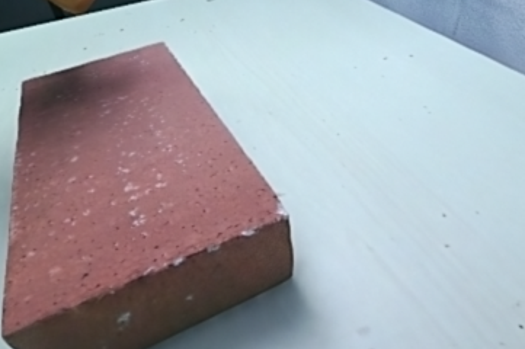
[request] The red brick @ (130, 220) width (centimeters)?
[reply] The width of the red brick @ (130, 220) is 11.9 centimeters.
